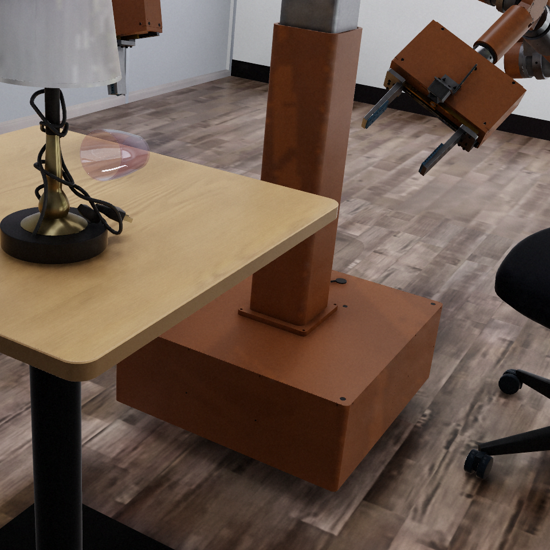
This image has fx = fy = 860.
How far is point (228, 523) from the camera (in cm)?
170.2
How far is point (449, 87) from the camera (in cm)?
107.7
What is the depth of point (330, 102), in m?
1.684
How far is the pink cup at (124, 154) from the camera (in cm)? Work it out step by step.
Real size ≈ 10.9 cm
Edges: (79, 154), (149, 154)
Apparent size = 149 - 79 = 70 px
Depth = focal length × real size / apparent size = 860 × 10.9 / 70 = 133.9 cm
